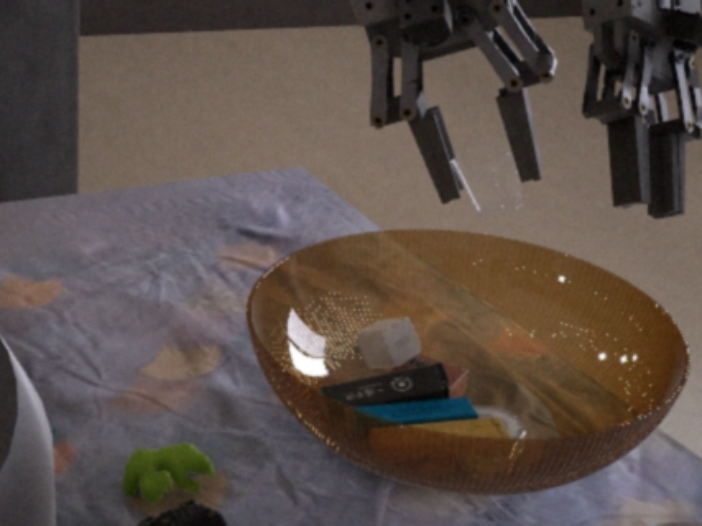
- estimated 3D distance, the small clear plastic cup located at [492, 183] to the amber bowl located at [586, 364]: 15 centimetres
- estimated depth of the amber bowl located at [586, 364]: 93 centimetres
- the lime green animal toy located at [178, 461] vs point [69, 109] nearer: the lime green animal toy located at [178, 461]
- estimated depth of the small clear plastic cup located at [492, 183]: 85 centimetres
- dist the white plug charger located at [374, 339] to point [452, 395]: 6 centimetres
